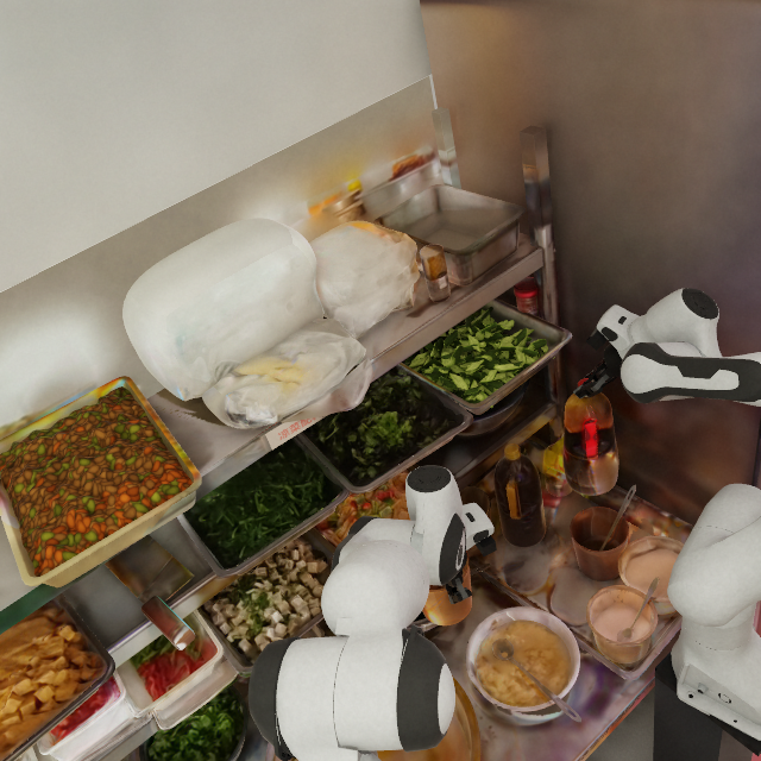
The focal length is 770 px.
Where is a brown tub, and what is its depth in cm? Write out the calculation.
Position in the image: (590, 529)
Endpoints: (599, 506), (599, 581)
Apparent size = 581 - 506 = 75 px
Physical size ~ 16.4 cm
Distance from the camera = focal length * physical size / apparent size = 770 * 16.4 / 75 = 168.4 cm
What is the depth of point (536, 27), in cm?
134.5
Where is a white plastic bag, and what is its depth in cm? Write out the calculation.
Position in the image: (255, 275)
Endpoints: (139, 355), (310, 245)
Apparent size = sqrt((310 - 139)**2 + (355 - 245)**2) = 203 px
Physical size ~ 36.1 cm
Distance from the camera = focal length * physical size / apparent size = 770 * 36.1 / 203 = 136.9 cm
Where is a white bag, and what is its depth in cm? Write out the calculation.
Position in the image: (363, 256)
Endpoints: (359, 221), (375, 323)
Apparent size = sqrt((375 - 359)**2 + (323 - 221)**2) = 103 px
Physical size ~ 20.5 cm
Distance from the camera = focal length * physical size / apparent size = 770 * 20.5 / 103 = 153.3 cm
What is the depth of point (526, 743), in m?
1.474
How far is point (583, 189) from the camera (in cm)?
146.7
